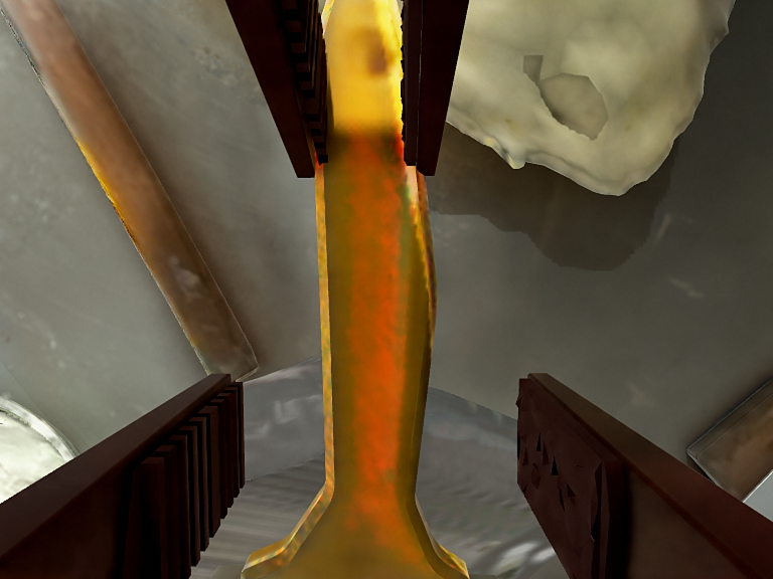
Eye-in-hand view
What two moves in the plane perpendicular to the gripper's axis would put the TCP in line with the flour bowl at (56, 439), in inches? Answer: 6.7 to the left / 2.6 down
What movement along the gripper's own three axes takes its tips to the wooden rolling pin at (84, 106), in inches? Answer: 6.2 to the left / 4.3 up / 7.6 forward
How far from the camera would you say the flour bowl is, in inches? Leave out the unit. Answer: 11.5
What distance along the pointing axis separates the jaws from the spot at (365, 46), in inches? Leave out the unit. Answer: 0.4
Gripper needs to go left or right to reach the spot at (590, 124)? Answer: right
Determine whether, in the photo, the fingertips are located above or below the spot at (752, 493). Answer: Above.
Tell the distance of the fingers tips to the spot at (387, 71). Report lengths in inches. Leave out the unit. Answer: 2.8
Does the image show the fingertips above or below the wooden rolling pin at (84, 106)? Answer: Below.
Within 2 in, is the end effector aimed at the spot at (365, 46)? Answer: No.
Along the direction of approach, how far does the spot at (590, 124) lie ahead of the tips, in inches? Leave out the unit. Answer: 5.9
